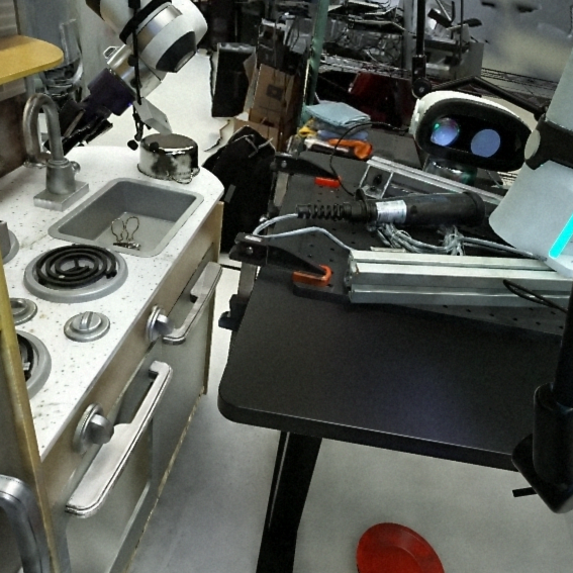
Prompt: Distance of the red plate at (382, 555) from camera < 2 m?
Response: Yes.

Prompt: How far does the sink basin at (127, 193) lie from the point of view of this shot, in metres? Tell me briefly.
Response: Around 0.996 m.

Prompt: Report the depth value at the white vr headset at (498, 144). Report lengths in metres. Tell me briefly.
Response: The camera is 0.760 m from the white vr headset at (498, 144).

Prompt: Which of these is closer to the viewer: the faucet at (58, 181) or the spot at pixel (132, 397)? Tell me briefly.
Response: The spot at pixel (132, 397) is the nearer one.

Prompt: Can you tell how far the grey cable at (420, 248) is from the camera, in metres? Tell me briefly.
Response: Looks like 0.577 m.

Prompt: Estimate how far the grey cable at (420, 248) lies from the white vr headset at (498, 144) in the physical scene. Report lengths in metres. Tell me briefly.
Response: About 0.316 m, straight-line.

